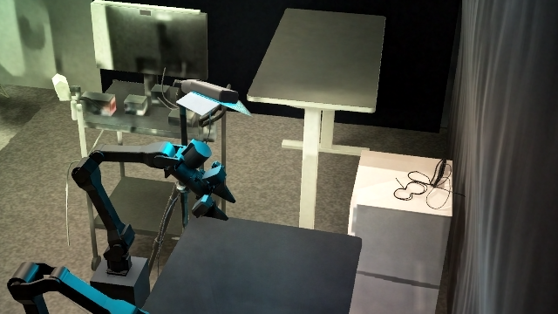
Prompt: I need to know: is the tripod stand @ (222, 95) over 3 meters from the camera? (yes/no)
Response: no

Prompt: Please report the distance between the lens and the table @ (326, 85). Reply in plain English.
Response: The camera is 3.5 meters from the table @ (326, 85).

Prompt: How far back from the lens is the spot at pixel (154, 187)? Reply in plain English.
Response: Looks like 3.8 meters.

Prompt: Who is nearer to the camera, the spot at pixel (503, 37) or the spot at pixel (553, 286)? Reply in plain English.
Response: Going with the spot at pixel (553, 286).

Prompt: 1.6 meters: is the spot at pixel (146, 76) farther than that from the camera? (yes/no)
Response: yes

Prompt: distance camera the spot at pixel (356, 289)
Reply in plain English.
Response: Around 3.3 meters.

Prompt: how far between the table @ (326, 85) and the tripod stand @ (222, 95)
Reply in plain English.
Response: Roughly 1.7 meters.

